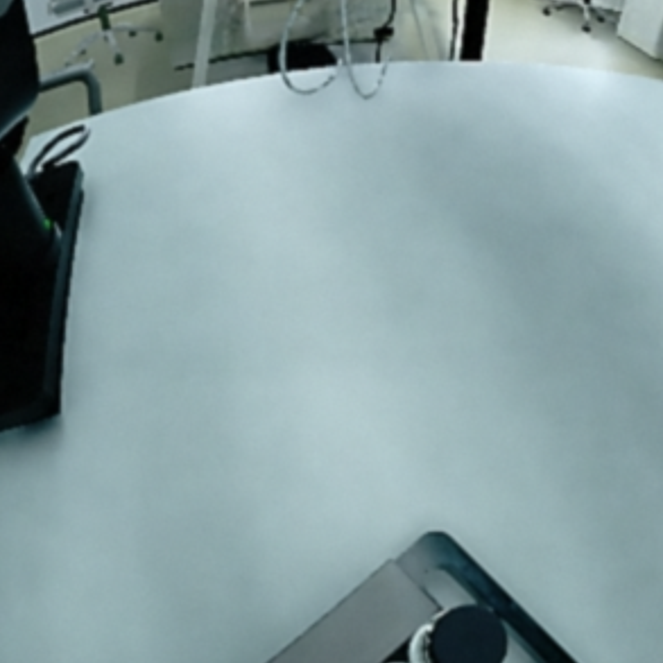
(1) Of the black rubber stopper near (458, 643) and the spot at pixel (116, 311), is the latter farther from the camera?
Solution: Yes
(2) how far away is the spot at pixel (505, 123) from the camera in this shot
Solution: 36.8 cm
(3) depth check: the spot at pixel (347, 107) vs the spot at pixel (263, 523), which is farther
Solution: The spot at pixel (347, 107)
(4) Give me the direct distance from the black rubber stopper near (458, 643) to the spot at pixel (659, 218).
Solution: 31.9 cm
(5) What's the spatial distance between the spot at pixel (655, 188) and the spot at pixel (347, 107)?
Solution: 23.7 cm
(6) So how far is the spot at pixel (263, 523) from the spot at pixel (116, 311)?
Solution: 13.8 cm
(7) Less than 20 cm from the camera: is that where the spot at pixel (655, 188) is?
Solution: No
